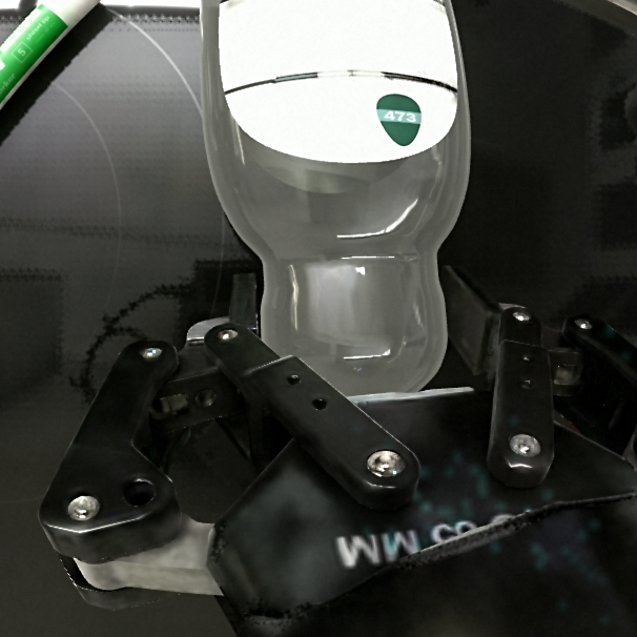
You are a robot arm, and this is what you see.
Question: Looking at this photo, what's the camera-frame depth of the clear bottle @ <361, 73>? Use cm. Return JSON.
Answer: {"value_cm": 12.3}

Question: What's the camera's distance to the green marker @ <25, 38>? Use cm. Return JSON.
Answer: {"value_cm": 14.0}

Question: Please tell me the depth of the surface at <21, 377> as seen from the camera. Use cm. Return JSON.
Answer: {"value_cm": 16.7}

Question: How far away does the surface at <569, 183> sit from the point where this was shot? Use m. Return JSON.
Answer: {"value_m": 0.192}

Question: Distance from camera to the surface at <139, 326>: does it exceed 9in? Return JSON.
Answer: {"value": false}

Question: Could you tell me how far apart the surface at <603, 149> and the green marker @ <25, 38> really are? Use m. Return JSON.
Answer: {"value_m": 0.253}

